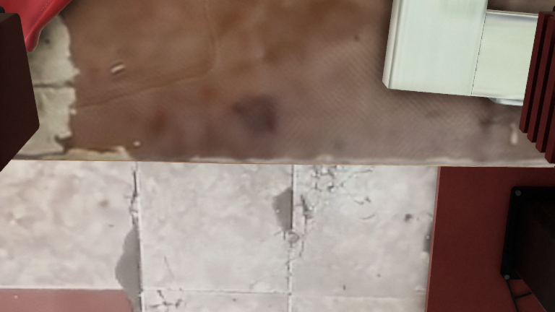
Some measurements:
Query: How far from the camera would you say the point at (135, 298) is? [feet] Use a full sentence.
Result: The depth of the point at (135, 298) is 4.3 feet.
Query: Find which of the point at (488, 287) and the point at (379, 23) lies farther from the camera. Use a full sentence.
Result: Between the point at (379, 23) and the point at (488, 287), the one that lies farther from the camera is the point at (488, 287).
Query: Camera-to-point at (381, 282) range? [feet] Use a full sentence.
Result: The point at (381, 282) sits 4.3 feet from the camera.
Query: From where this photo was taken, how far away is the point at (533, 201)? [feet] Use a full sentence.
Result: The point at (533, 201) is at a depth of 3.8 feet.
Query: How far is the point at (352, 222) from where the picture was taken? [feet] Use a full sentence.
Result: From the lens, the point at (352, 222) is about 4.1 feet away.
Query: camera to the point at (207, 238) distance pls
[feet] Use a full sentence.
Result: The estimated depth of the point at (207, 238) from the camera is 4.2 feet.
